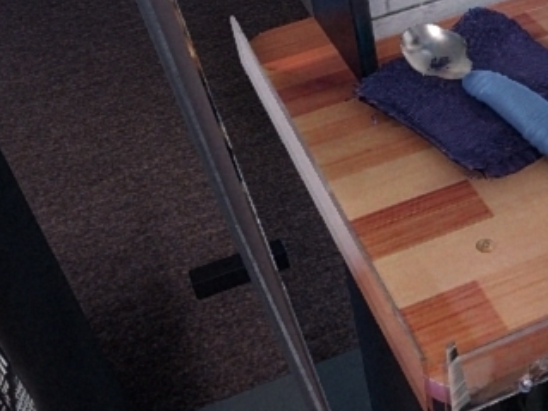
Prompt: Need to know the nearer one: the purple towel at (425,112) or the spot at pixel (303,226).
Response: purple towel at (425,112)

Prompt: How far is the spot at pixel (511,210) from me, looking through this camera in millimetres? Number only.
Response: 386

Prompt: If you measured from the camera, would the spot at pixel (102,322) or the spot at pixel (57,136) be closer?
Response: spot at pixel (102,322)

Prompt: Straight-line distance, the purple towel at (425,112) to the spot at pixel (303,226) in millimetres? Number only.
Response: 744

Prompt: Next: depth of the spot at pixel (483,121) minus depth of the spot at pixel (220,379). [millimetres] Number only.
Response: -591

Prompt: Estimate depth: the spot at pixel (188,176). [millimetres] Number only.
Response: 1302

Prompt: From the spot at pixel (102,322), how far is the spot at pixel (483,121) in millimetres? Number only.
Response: 783

